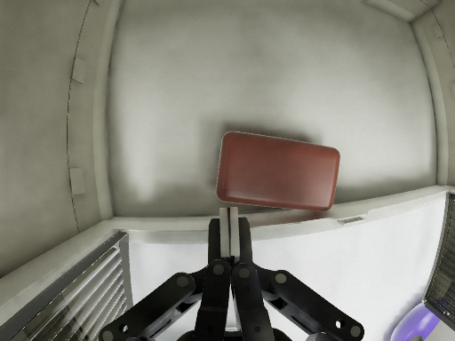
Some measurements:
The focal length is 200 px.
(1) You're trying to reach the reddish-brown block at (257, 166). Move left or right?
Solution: right
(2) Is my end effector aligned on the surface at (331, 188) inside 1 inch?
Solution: no
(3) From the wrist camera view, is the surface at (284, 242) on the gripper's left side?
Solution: no
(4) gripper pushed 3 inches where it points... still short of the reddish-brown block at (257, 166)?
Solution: no
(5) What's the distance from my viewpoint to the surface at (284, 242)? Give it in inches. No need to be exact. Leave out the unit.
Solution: 8
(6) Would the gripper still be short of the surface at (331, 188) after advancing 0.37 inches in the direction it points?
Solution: yes
